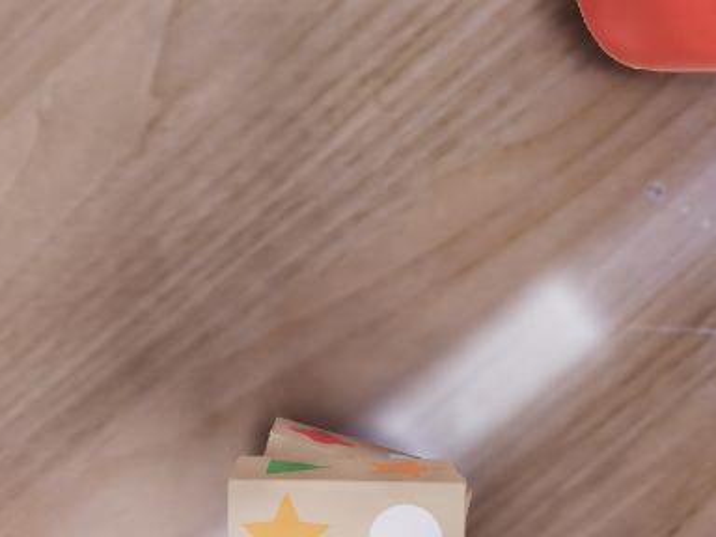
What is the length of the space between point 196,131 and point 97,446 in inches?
3.33

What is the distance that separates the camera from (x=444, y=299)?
23.4 centimetres

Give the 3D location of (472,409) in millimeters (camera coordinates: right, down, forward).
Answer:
(29, 36, 234)

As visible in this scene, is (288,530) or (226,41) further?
(226,41)

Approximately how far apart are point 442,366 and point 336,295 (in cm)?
3.3

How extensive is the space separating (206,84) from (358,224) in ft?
0.175

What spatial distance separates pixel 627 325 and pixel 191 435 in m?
0.115

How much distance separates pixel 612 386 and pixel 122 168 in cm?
13.8

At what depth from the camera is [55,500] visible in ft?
0.758

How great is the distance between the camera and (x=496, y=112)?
23.5cm

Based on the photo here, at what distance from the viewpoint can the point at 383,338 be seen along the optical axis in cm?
23.4

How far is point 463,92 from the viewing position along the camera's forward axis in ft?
0.771

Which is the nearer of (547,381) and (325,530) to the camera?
(325,530)

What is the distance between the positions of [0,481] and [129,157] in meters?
0.089

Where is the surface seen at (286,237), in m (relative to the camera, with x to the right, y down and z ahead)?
(-0.018, -0.008, 0.233)

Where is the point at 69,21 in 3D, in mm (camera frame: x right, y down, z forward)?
(-74, -64, 232)

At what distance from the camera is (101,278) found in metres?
0.232

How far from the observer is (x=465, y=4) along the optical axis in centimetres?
23.5

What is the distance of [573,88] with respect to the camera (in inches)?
9.29

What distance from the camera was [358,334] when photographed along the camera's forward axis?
0.234m
